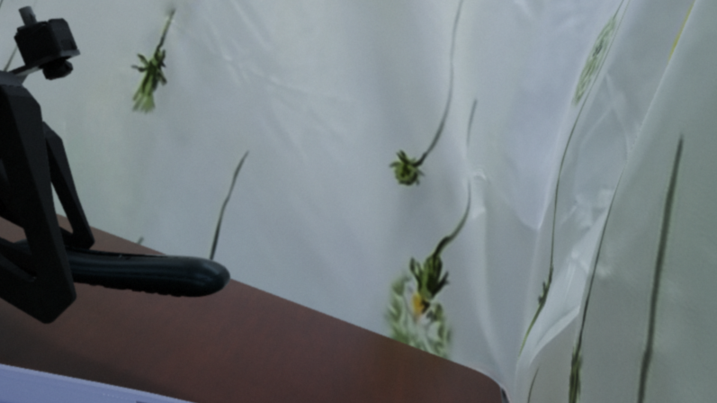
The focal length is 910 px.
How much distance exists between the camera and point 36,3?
987mm

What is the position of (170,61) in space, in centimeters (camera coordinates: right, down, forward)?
(-20.1, -14.9, 97.3)

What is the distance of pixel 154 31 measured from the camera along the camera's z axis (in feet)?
3.185

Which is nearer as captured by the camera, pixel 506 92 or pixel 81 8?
pixel 506 92

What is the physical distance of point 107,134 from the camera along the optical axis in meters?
1.000

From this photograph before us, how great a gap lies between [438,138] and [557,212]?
0.258m

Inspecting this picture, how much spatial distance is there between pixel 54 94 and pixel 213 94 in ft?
0.588

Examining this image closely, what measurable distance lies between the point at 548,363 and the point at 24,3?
2.340ft

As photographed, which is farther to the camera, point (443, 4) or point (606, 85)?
point (443, 4)

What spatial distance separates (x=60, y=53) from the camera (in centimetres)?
54.4

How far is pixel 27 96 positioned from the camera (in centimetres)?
32.8

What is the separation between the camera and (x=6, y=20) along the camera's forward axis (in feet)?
3.262

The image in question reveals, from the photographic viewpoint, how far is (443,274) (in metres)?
0.915

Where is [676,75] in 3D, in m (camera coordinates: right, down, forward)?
(0.117, -0.046, 0.331)

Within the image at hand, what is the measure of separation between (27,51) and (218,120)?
0.433 metres

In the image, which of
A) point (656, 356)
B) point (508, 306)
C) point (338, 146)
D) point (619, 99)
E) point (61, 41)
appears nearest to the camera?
point (656, 356)

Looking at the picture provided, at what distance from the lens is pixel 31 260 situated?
560mm
